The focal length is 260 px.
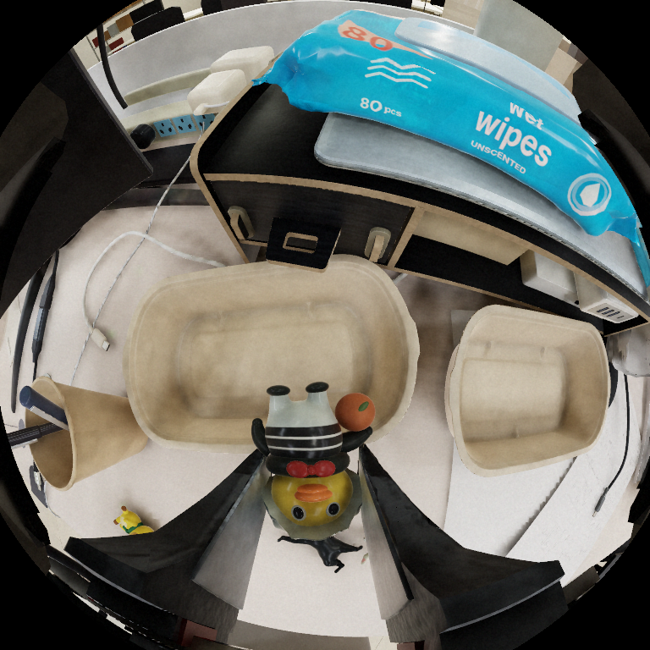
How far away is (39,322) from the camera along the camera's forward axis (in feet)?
0.603

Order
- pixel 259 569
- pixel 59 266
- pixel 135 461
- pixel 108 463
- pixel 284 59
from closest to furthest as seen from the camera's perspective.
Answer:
pixel 284 59, pixel 108 463, pixel 259 569, pixel 135 461, pixel 59 266

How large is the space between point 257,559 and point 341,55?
32.0 centimetres

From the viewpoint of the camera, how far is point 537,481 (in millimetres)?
156

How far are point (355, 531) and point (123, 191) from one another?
0.359 metres

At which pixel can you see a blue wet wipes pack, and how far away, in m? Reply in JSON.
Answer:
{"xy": [404, 85], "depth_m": 0.066}

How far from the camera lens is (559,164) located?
0.061 meters

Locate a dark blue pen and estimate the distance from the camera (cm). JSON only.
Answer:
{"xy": [52, 410], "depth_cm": 7.7}

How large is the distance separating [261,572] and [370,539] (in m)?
0.177

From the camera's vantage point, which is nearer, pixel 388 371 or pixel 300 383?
pixel 388 371

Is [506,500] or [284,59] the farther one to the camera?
[506,500]

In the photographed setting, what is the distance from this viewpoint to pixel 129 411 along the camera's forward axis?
155mm

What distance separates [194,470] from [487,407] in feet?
0.795

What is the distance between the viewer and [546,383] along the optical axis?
176 mm

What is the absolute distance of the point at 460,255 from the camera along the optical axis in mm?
162

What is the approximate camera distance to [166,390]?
165mm

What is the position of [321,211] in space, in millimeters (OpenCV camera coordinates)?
(-2, -57, 121)

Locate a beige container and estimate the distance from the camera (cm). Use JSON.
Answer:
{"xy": [552, 413], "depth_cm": 16.9}

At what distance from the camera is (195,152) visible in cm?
9.2

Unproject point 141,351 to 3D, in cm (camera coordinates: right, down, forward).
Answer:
(-13.0, 1.9, 15.1)
